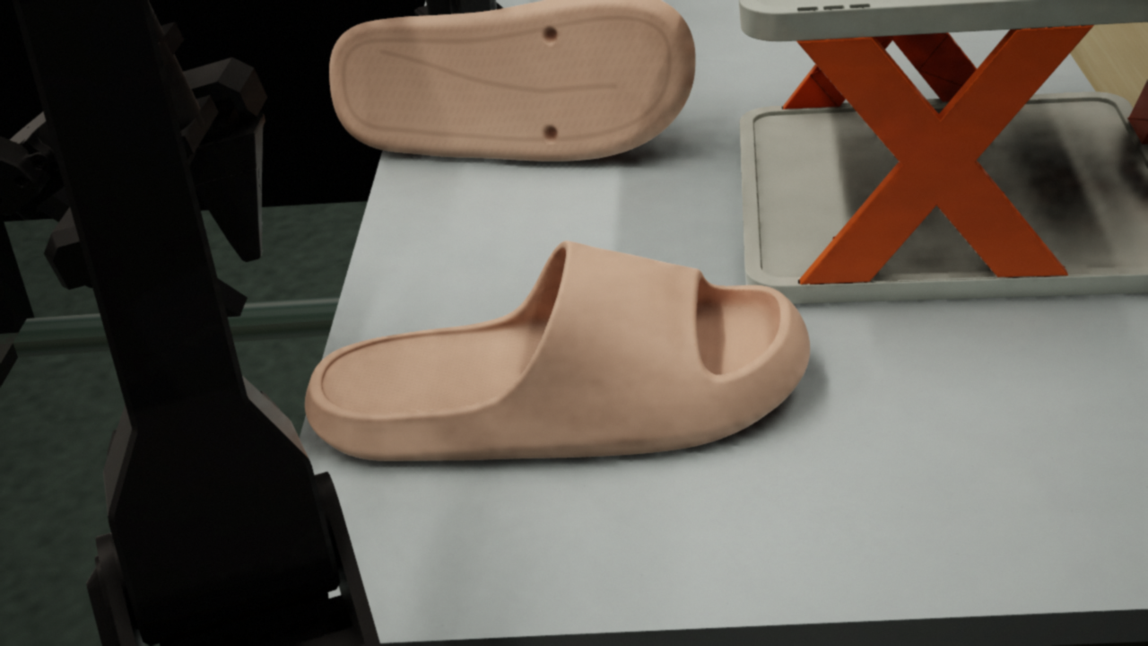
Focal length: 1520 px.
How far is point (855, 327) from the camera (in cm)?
83.9
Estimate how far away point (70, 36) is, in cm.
46.4
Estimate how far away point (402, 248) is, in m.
0.959
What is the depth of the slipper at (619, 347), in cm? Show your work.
True size ≈ 25.4 cm
Edges: (327, 355), (809, 342)
Size in the image = sqrt((809 - 327)^2 + (355 - 342)^2) = 482 px
Distance = focal length * true size / size in the image = 1520 * 25.4 / 482 = 80.1 cm
